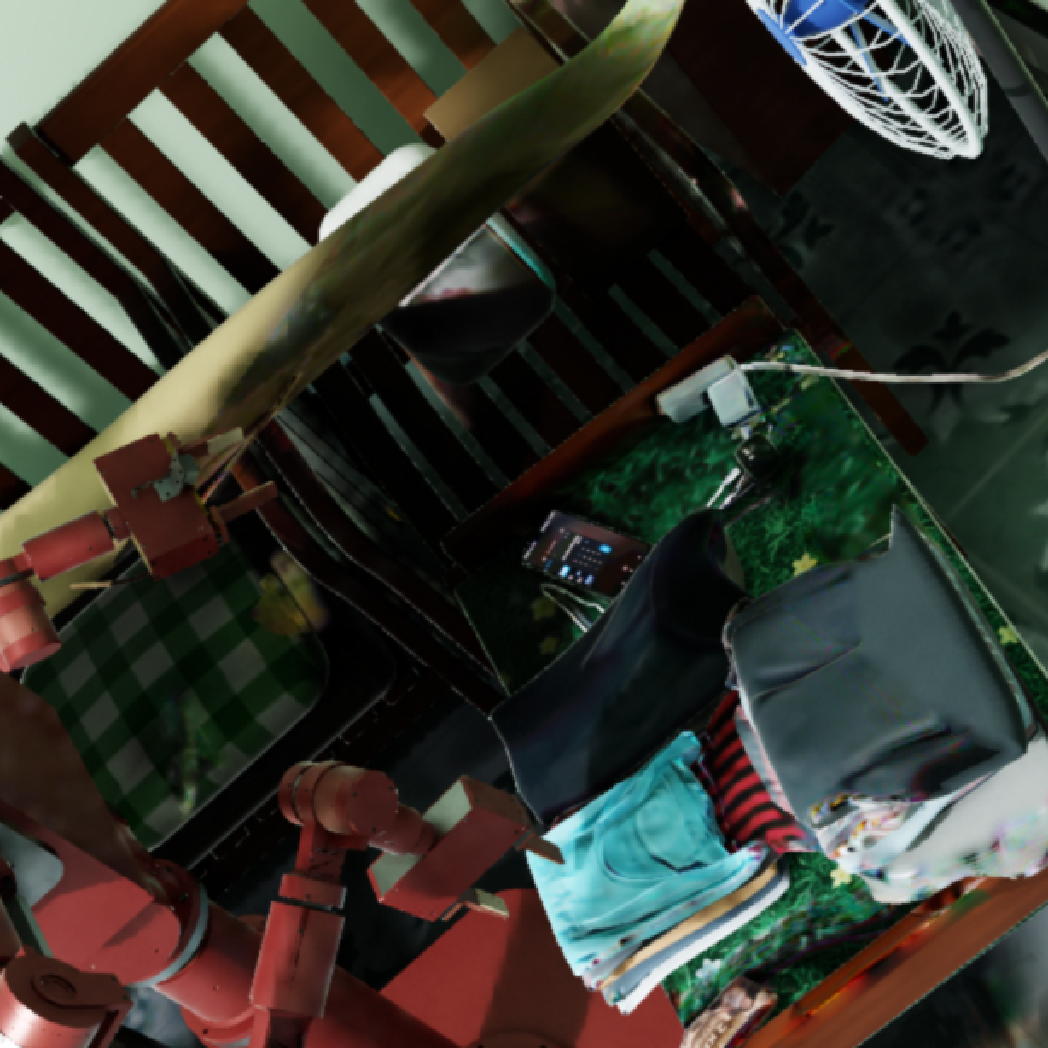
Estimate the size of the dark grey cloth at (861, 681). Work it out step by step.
Physical size: about 23.8 cm
Endpoints: (759, 737), (974, 621)
Size in the image = sqrt((974 - 759)^2 + (737 - 621)^2) = 244 px
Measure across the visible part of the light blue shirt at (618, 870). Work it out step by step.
Physical size: about 20.7 cm
Endpoints: (548, 918), (714, 806)
Size in the image = sqrt((714 - 548)^2 + (918 - 806)^2) = 200 px
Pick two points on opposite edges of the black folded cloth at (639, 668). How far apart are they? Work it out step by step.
Physical size: about 32.0 cm
Endpoints: (518, 792), (728, 578)
Size in the image = sqrt((728 - 518)^2 + (792 - 578)^2) = 300 px
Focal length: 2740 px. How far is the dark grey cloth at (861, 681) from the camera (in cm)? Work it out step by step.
Depth = focal length * physical size / size in the image = 2740 * 23.8 / 244 = 267.3 cm
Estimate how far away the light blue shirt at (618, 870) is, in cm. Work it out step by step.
Depth = focal length * physical size / size in the image = 2740 * 20.7 / 200 = 283.6 cm
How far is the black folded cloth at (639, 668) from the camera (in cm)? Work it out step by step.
Depth = focal length * physical size / size in the image = 2740 * 32.0 / 300 = 292.3 cm
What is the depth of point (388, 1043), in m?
2.852
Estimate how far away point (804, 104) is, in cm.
389.3
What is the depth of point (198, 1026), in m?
2.734
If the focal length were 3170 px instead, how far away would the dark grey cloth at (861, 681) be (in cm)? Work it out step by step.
Depth = focal length * physical size / size in the image = 3170 * 23.8 / 244 = 309.2 cm
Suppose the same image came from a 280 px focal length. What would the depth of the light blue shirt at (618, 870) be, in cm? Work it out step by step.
Depth = focal length * physical size / size in the image = 280 * 20.7 / 200 = 29.0 cm
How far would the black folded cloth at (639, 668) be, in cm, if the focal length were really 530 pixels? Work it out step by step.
Depth = focal length * physical size / size in the image = 530 * 32.0 / 300 = 56.5 cm
